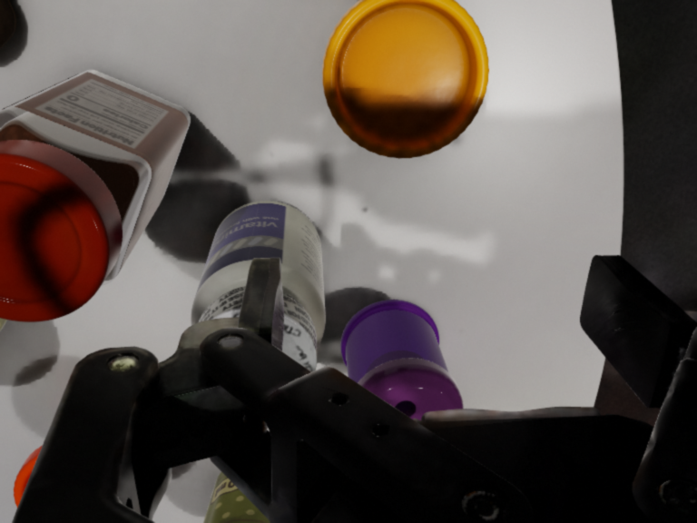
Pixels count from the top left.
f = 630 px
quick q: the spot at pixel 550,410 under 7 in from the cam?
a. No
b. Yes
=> b.
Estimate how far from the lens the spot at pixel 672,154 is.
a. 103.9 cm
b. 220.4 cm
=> a.
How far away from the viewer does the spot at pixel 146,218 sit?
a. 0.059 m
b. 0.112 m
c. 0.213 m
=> c.
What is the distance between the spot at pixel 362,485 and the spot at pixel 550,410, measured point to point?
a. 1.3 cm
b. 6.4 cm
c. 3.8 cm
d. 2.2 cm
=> c.
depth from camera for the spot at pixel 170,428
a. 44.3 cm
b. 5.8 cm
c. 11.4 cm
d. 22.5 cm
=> c.
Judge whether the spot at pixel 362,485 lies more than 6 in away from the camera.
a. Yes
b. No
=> b.
